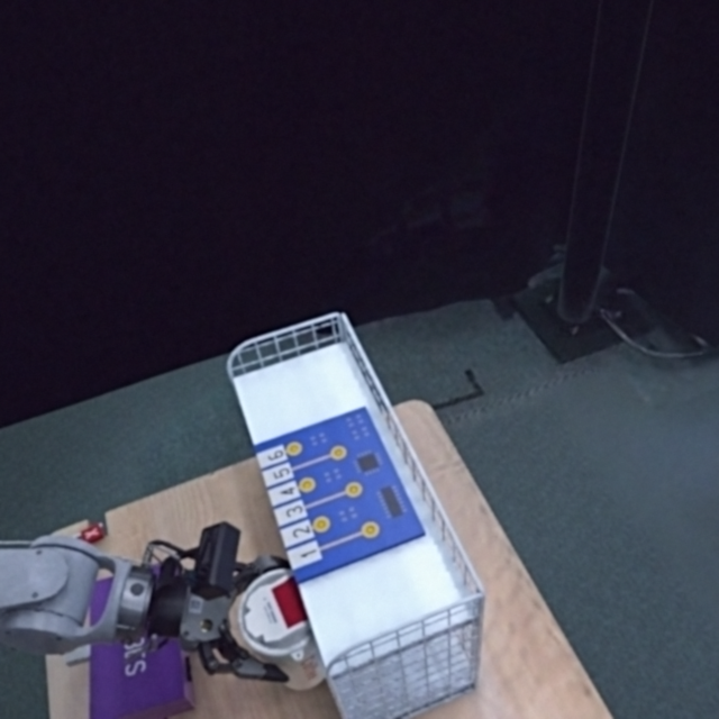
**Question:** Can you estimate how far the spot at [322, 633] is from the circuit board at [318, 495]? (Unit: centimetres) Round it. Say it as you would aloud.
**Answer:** Fourteen centimetres.

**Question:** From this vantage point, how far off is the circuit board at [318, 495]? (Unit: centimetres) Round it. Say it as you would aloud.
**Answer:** Seventy-five centimetres.

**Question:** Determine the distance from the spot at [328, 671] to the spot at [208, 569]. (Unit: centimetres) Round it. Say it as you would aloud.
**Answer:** Fourteen centimetres.

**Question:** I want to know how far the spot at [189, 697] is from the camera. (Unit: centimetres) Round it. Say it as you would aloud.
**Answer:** Eighty-one centimetres.

